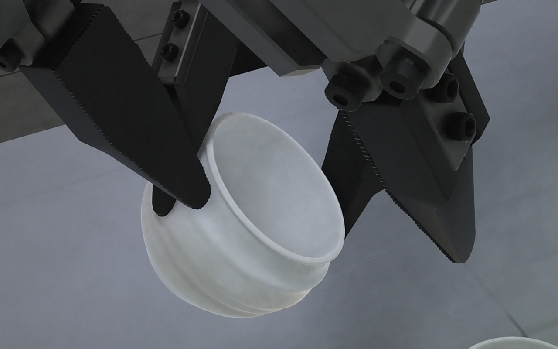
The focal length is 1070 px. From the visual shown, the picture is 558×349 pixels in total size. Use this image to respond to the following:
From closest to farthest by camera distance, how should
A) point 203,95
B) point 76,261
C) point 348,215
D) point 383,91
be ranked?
1. point 383,91
2. point 203,95
3. point 348,215
4. point 76,261

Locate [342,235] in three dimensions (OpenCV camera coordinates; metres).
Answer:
(0.019, 0.018, 0.320)

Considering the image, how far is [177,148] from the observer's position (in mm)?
260

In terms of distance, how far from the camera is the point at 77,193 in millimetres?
652

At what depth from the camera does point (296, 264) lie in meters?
0.299

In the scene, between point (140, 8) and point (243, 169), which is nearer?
point (243, 169)

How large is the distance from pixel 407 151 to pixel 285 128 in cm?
51.3

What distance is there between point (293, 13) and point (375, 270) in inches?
17.92

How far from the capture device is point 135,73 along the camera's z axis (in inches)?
9.67

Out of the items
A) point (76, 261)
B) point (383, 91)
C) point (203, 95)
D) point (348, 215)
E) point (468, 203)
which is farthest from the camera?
point (76, 261)

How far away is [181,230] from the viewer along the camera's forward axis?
11.64 inches

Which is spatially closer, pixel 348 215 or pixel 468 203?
pixel 468 203

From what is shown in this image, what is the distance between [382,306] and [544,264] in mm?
99

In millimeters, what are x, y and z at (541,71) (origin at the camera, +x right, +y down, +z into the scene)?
(182, -72, 739)

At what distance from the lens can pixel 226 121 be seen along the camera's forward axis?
0.317m

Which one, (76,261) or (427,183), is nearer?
(427,183)

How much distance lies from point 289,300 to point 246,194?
0.163 ft

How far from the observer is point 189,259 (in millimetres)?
296

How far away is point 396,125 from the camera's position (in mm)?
178

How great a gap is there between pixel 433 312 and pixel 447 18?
42.7 cm

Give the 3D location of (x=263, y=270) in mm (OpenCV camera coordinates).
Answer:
(-4, 27, 296)

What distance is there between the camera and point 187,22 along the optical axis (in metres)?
0.298

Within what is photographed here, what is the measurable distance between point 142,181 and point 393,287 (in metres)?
0.173
